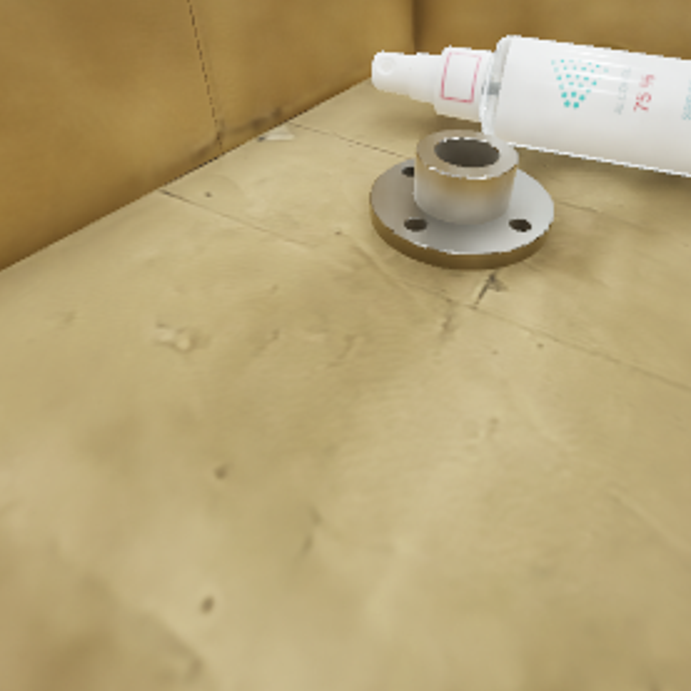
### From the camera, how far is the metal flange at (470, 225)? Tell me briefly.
Maybe 13.3cm.

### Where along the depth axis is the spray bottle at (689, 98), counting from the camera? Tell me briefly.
Roughly 12.8cm from the viewpoint.

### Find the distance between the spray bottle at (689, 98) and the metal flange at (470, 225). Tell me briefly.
Just about 8.8cm.

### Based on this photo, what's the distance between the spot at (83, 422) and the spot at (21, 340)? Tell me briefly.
Around 3.0cm, point to point.

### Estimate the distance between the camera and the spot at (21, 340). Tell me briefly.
Close to 12.6cm.

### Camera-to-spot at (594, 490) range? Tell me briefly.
Its depth is about 9.1cm.

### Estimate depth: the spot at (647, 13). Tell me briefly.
Around 17.2cm.

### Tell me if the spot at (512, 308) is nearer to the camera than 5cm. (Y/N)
N

